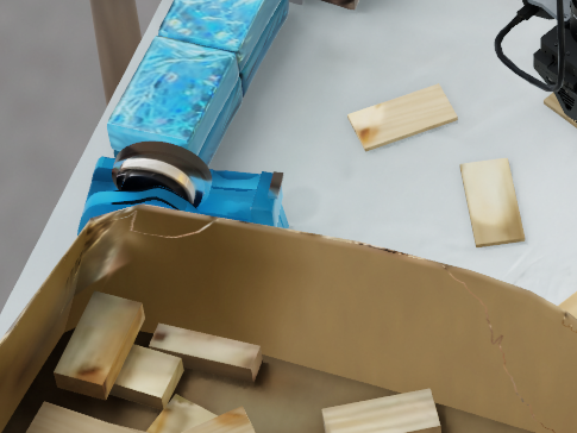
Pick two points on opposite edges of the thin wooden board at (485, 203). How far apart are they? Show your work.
Physical size ≈ 4.8 cm
Endpoints: (467, 207), (516, 197)
Apparent size = √((516 − 467)² + (207 − 197)²) = 50 px
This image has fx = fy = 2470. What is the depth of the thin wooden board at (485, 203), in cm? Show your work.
Distance = focal length × physical size / apparent size = 2470 × 4.8 / 50 = 237.1 cm
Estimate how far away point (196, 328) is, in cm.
222.5
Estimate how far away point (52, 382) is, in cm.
220.8
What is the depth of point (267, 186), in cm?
227.4
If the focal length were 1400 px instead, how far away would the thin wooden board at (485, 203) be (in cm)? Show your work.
Distance = focal length × physical size / apparent size = 1400 × 4.8 / 50 = 134.4 cm
